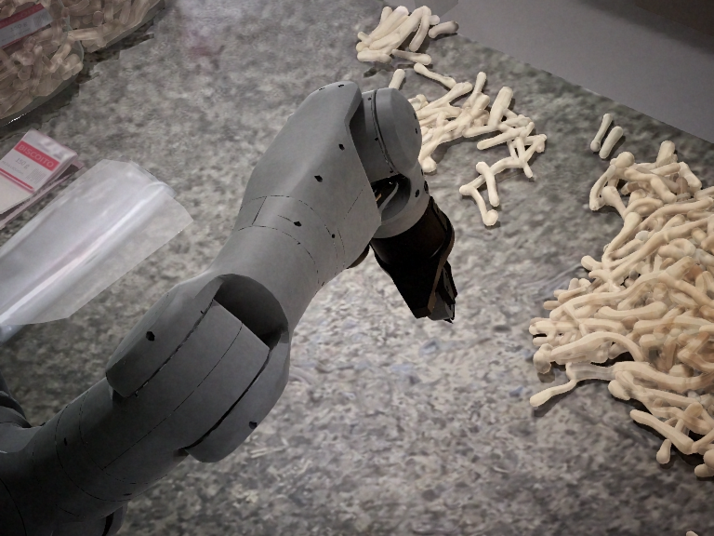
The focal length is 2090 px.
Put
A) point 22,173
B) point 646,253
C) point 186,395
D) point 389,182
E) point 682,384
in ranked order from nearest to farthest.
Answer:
point 186,395 < point 389,182 < point 682,384 < point 646,253 < point 22,173

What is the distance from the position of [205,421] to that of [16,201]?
4.052ft

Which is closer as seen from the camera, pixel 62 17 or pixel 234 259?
pixel 234 259

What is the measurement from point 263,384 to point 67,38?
140.6 centimetres

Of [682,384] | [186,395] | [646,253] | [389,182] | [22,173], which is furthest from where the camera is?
[22,173]

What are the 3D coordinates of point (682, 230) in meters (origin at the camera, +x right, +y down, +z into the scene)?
(0.369, -0.043, 2.372)

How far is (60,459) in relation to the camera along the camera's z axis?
1.645 meters

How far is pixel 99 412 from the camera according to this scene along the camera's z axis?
1.592 meters

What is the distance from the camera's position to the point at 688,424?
7.211 feet

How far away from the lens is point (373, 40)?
9.234 feet

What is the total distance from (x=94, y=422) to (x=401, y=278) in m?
0.396

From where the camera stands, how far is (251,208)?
5.447ft

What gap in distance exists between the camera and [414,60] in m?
2.768

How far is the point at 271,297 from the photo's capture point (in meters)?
1.586

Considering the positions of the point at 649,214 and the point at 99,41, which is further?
the point at 99,41

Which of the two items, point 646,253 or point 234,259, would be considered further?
point 646,253

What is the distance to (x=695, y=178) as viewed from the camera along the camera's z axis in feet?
8.151

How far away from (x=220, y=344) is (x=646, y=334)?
0.861m

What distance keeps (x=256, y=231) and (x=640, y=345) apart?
0.787 m

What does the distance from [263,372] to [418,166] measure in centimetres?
34.8

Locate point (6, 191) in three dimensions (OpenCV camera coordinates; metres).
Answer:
(-0.457, -0.100, 2.731)

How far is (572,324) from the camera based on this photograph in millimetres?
2342

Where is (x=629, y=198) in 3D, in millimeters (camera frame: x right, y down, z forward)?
(322, -82, 2471)
